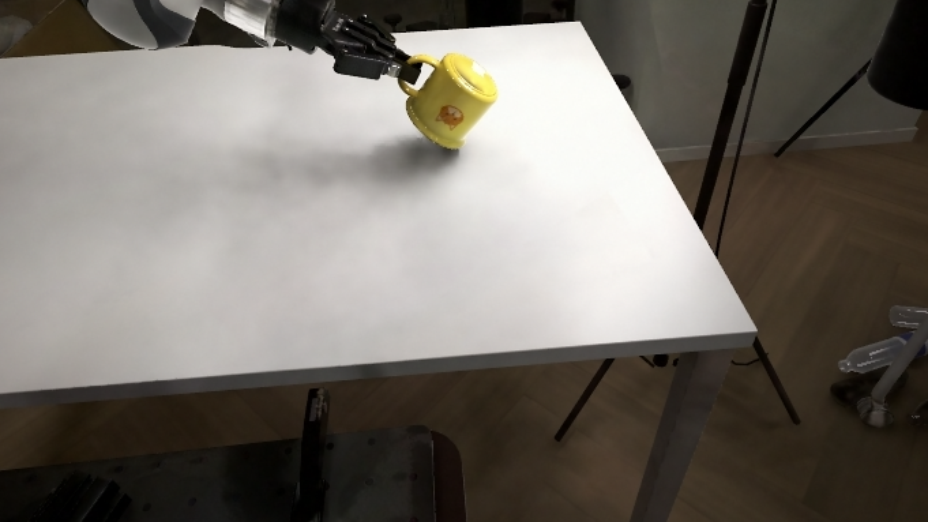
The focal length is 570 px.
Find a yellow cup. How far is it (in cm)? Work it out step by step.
Location: (449, 113)
Opposite edges: (416, 127), (468, 57)
Apparent span = √((468 − 416)² + (127 − 57)²) = 87 px
Physical span ≈ 11.4 cm
Depth = focal length × physical span / apparent span = 570 × 11.4 / 87 = 74.7 cm
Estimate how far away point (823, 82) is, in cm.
187.6
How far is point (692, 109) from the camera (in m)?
1.901
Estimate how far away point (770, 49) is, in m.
1.785
